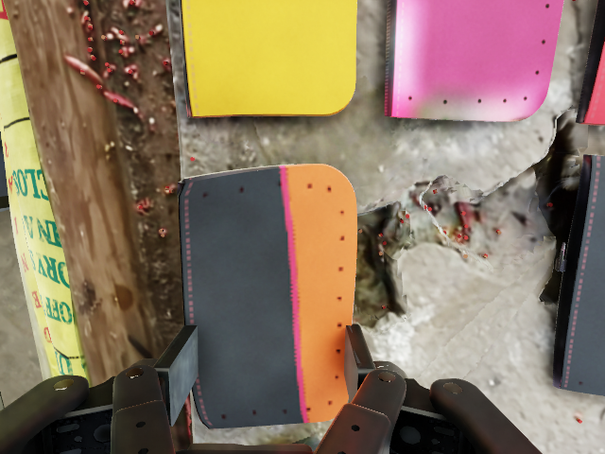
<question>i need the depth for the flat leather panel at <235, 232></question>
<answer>about 0.140 m</answer>
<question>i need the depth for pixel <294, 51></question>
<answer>about 0.143 m</answer>
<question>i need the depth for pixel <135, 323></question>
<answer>about 0.198 m</answer>
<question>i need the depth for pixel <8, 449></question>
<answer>about 0.082 m</answer>
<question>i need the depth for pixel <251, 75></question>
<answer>about 0.143 m</answer>
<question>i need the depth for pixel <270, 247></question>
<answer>about 0.142 m</answer>
